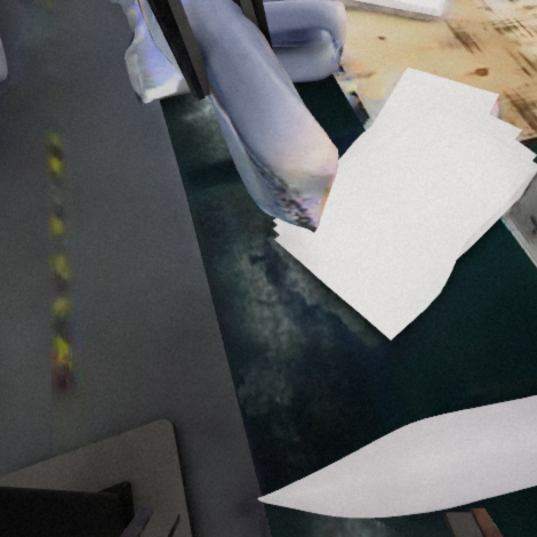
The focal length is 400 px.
**Question:** The packed bag at (297,166) — left of the gripper or not?
**Answer:** Yes

**Question:** If I'm the end effector, what's the offset to pixel (387,112) from my fingertips? No need to be exact.
**Answer:** Right by 0.08 m, up by 0.22 m and forward by 0.38 m

**Question:** What vertical jog, in the end effector's frame, puts the fingertips in line with the packed bag at (297,166)? No need to be exact.
**Answer:** Up by 0.12 m

**Question:** Robot, how far are your fingertips from pixel (320,531)? No need to be exact.
**Answer:** 0.17 m

**Question:** What lateral offset separates pixel (507,480) from the gripper's fingertips? No need to be exact.
**Answer:** Right by 0.10 m

